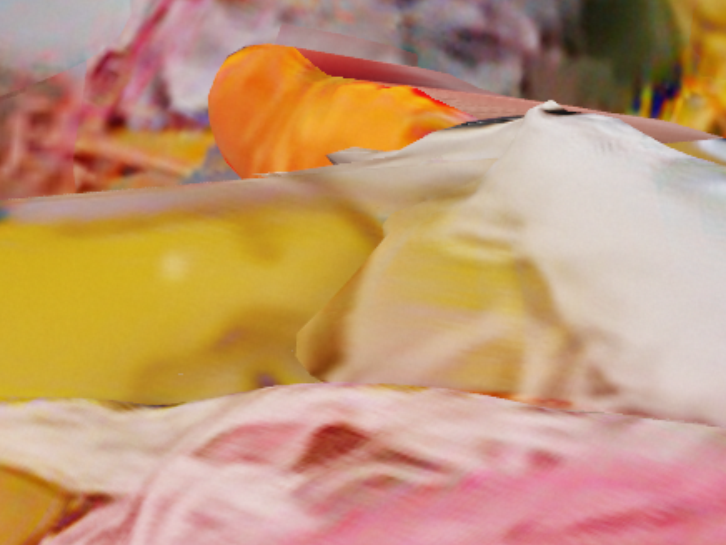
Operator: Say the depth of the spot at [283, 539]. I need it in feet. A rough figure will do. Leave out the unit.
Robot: 2
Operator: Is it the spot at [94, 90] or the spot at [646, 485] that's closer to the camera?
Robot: spot at [646, 485]
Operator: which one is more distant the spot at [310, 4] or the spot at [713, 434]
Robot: spot at [310, 4]
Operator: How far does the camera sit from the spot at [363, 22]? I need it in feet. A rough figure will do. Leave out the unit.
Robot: 4
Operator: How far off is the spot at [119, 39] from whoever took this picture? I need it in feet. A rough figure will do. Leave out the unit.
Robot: 4
